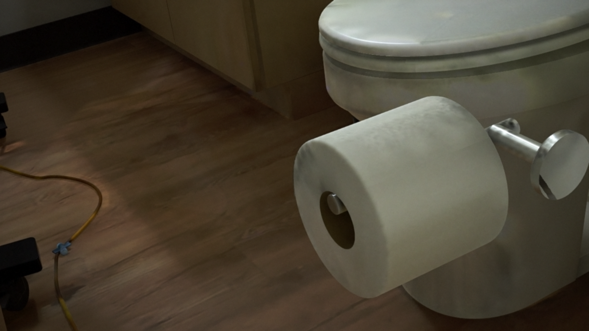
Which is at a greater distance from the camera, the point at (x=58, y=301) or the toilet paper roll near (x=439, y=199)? point at (x=58, y=301)
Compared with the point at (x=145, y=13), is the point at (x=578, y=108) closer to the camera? yes
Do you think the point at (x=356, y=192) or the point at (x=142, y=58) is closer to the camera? point at (x=356, y=192)
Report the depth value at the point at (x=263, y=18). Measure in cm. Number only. 172.8
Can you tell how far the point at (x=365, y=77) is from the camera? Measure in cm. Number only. 97.7
